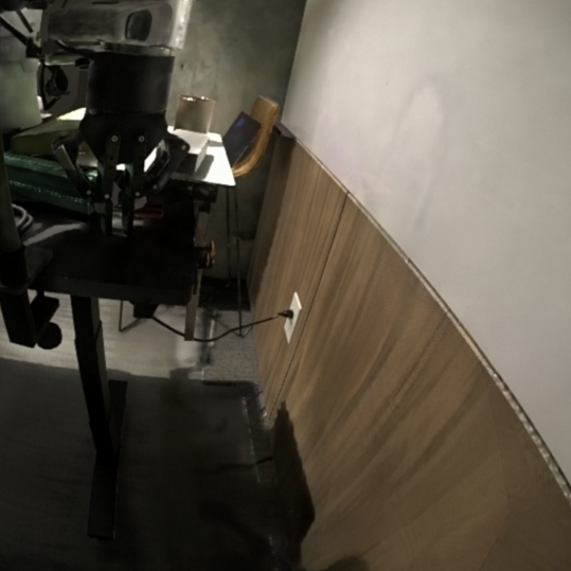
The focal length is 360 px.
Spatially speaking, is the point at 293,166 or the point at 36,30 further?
the point at 293,166

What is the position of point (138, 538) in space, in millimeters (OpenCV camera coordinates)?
(-396, 740, 796)

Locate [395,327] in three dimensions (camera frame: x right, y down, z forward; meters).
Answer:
(0.183, 0.072, 0.579)

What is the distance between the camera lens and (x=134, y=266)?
1.028 ft

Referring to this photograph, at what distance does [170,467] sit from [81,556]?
42.1 centimetres

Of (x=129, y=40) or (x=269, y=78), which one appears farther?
(x=269, y=78)

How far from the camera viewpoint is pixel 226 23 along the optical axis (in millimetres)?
1248

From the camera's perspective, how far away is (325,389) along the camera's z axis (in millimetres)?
825

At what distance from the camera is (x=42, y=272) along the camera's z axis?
266 mm

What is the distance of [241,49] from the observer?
132.8 cm

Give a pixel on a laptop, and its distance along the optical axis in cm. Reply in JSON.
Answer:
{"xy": [247, 123], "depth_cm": 130.0}

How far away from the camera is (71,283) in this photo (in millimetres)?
274

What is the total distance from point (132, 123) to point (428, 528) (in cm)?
60.7

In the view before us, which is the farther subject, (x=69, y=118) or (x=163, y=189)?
(x=69, y=118)

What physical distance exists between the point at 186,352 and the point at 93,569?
0.954 m

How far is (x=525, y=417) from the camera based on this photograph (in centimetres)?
30.5

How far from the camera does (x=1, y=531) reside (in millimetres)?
631

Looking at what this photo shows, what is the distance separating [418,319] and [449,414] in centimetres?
15.4
